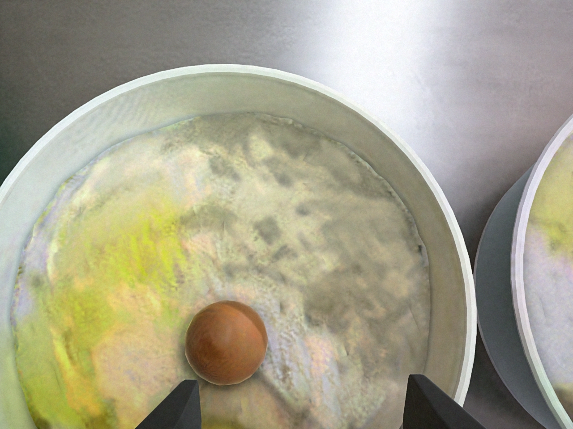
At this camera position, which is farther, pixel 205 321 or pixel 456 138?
pixel 456 138

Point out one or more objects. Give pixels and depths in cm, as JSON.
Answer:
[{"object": "brown ball", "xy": [211, 343], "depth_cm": 15.5}, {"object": "food bowl", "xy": [489, 277], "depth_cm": 20.5}]

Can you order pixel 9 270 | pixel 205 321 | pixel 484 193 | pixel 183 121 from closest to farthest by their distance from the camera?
pixel 205 321 < pixel 9 270 < pixel 183 121 < pixel 484 193

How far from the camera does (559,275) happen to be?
191 mm

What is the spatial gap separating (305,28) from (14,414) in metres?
0.204

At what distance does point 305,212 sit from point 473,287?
65 mm

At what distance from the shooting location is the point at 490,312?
204 millimetres

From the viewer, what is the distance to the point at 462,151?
24.5 centimetres

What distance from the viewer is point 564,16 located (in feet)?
0.852

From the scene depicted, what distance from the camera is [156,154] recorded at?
0.645ft

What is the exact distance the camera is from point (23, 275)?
0.184 meters

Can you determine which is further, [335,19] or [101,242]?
[335,19]

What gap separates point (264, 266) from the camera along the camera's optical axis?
0.194 metres

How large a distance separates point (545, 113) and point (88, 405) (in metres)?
0.233

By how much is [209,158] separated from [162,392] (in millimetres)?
84

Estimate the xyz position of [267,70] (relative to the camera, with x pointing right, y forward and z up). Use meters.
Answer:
(-0.007, 0.179, 0.050)

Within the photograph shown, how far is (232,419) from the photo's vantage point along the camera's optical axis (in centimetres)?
16.9

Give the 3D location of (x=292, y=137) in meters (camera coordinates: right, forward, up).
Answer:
(0.002, 0.200, 0.029)
